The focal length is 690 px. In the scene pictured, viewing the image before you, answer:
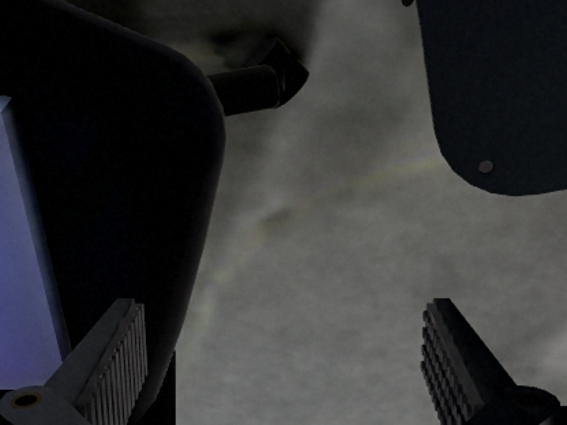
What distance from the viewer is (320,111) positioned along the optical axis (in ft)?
2.589

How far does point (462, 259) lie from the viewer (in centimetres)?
90.7

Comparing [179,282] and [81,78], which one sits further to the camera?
[179,282]

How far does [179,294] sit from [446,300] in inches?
7.23

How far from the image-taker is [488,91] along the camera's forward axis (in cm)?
50.0

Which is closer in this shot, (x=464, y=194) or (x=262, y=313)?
(x=464, y=194)

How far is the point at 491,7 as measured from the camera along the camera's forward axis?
465 millimetres

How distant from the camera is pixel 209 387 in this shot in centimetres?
104.9

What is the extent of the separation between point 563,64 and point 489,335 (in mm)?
577

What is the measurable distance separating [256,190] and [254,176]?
0.020 metres

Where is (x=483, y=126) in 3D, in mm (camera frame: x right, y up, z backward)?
(149, 65, -516)

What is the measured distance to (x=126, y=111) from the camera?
0.281m

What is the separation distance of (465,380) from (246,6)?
627mm

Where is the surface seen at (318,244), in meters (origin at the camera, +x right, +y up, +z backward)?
(0.045, -0.041, -0.896)

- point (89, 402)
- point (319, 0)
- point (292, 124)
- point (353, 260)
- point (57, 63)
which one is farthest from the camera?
point (353, 260)

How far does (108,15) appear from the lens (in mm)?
730

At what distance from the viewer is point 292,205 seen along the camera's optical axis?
86.2cm

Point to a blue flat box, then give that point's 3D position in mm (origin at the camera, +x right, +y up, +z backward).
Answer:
(6, 296), at (-121, -36, -305)
